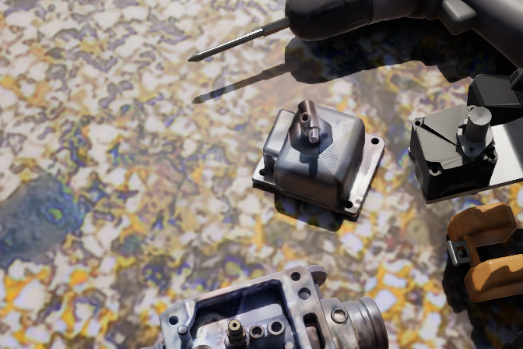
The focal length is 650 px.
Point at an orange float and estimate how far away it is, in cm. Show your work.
Pixel: (486, 229)
Edges: (471, 207), (505, 296)
Size in pixels = √((505 − 471)² + (296 − 207)²) = 95 px
True size ≈ 5.3 cm
Depth = focal length × true size / size in pixels = 650 × 5.3 / 95 = 36.3 cm
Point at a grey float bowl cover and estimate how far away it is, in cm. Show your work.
Pixel: (334, 161)
Edges: (268, 135), (372, 176)
Size in pixels = √((372 − 268)² + (176 − 135)²) = 112 px
True size ≈ 6.8 cm
Depth = focal length × true size / size in pixels = 650 × 6.8 / 112 = 39.5 cm
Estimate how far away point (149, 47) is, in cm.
43.8
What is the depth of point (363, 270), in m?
0.37
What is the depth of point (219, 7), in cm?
45.4
